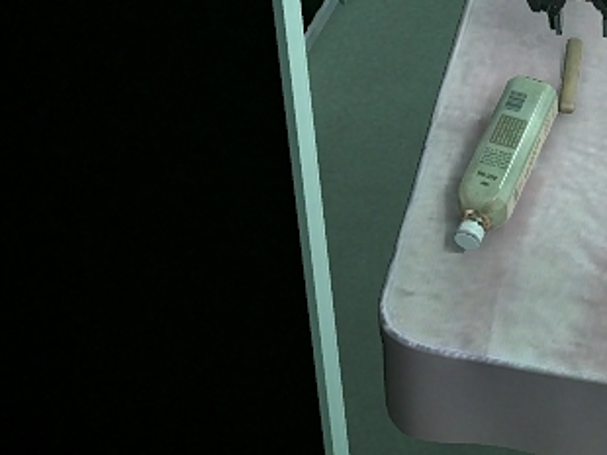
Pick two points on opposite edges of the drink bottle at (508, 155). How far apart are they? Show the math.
Physical size: about 6.6 cm
Edge pixels: (480, 142), (532, 166)
Apparent size = sqrt((532 - 480)^2 + (166 - 142)^2) = 57 px
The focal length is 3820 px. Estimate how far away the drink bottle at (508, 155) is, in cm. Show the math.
Distance = focal length * physical size / apparent size = 3820 * 6.6 / 57 = 442.3 cm
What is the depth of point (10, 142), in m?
3.839
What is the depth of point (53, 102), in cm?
374.2
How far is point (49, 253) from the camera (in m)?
3.971
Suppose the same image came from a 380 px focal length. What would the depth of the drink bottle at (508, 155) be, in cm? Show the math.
Distance = focal length * physical size / apparent size = 380 * 6.6 / 57 = 44.0 cm
